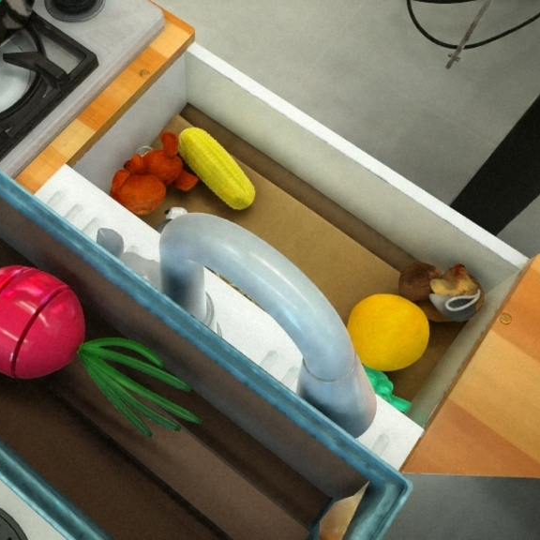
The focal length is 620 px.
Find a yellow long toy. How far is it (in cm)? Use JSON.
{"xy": [202, 147], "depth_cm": 55.2}
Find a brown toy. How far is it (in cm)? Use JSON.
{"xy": [418, 280], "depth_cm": 49.9}
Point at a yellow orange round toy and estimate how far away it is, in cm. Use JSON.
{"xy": [384, 341], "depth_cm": 47.6}
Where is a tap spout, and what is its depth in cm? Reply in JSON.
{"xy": [257, 268], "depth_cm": 21.9}
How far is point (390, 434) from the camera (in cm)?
41.4
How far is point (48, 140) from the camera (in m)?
0.482
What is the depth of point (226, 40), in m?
1.231
